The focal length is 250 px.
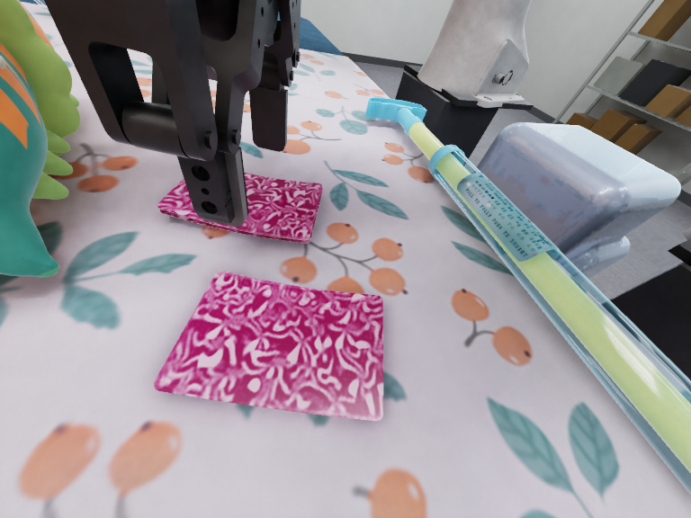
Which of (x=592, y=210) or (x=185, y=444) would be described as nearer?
(x=185, y=444)

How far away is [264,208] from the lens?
0.163 metres

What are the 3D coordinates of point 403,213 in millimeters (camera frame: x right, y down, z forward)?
(46, -36, 197)

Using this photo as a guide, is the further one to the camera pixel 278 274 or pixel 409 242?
pixel 409 242

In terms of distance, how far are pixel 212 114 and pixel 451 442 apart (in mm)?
146

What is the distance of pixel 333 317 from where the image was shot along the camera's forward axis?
0.410 ft

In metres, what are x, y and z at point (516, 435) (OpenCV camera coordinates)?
(0.075, 0.078, 0.110)

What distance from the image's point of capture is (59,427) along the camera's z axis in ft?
0.276

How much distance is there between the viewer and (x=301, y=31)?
21.70 inches

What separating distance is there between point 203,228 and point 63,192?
6.7 centimetres

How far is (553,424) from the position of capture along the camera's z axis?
0.382 ft

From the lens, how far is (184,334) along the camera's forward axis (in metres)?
0.103

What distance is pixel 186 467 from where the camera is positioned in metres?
0.084

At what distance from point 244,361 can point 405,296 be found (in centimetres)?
9.0

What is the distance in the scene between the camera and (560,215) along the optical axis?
0.348m

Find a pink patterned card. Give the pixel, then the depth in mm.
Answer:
(242,344), 109 mm

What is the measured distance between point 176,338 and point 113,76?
0.306 feet

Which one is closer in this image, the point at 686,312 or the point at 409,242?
the point at 409,242
